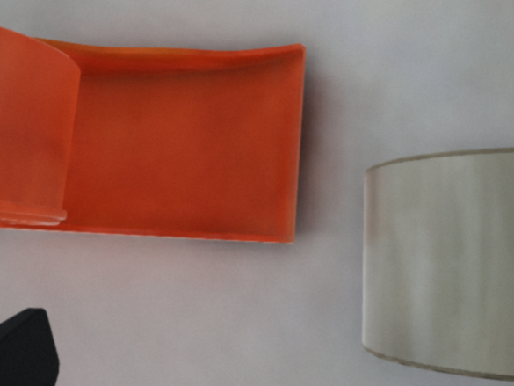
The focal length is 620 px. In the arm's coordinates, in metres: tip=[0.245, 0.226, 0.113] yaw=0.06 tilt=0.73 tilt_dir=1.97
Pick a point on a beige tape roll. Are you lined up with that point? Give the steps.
Beige tape roll: pixel (497, 246)
Where the gripper would land if it went straight down: (389, 319)
Error right in the picture ≈ 0.025 m
Error up in the picture ≈ 0.016 m
Picture right, in the arm's axes = (cos(yaw), sin(yaw)) = (cos(0.06), sin(0.06)) = (0.998, 0.060)
Picture up, in the arm's axes = (-sin(yaw), cos(yaw)) = (-0.060, 0.998)
Move = error right × picture right + error up × picture up = 0.025 × (0.998, 0.060) + 0.016 × (-0.060, 0.998) = (0.024, 0.017) m
Goal = tip + move = (0.245, 0.226) + (0.024, 0.017) = (0.269, 0.243) m
Length of the move = √(0.024² + 0.017²) = 0.029 m
Lined up (within 0.02 m)? 0.029 ≥ 0.02, so no
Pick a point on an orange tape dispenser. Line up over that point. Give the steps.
Orange tape dispenser: pixel (46, 127)
Where the gripper would land if it went straight down: (389, 319)
Error right in the picture ≈ -0.082 m
Error up in the picture ≈ 0.046 m
Picture right, in the arm's axes = (cos(yaw), sin(yaw)) = (cos(0.06), sin(0.06)) = (0.998, 0.060)
Picture up, in the arm's axes = (-sin(yaw), cos(yaw)) = (-0.060, 0.998)
Move = error right × picture right + error up × picture up = -0.082 × (0.998, 0.060) + 0.046 × (-0.060, 0.998) = (-0.085, 0.041) m
Goal = tip + move = (0.245, 0.226) + (-0.085, 0.041) = (0.160, 0.267) m
Length of the move = √((-0.085)² + 0.041²) = 0.094 m
Lined up to begin with (within 0.02 m)? 0.094 ≥ 0.02, so no
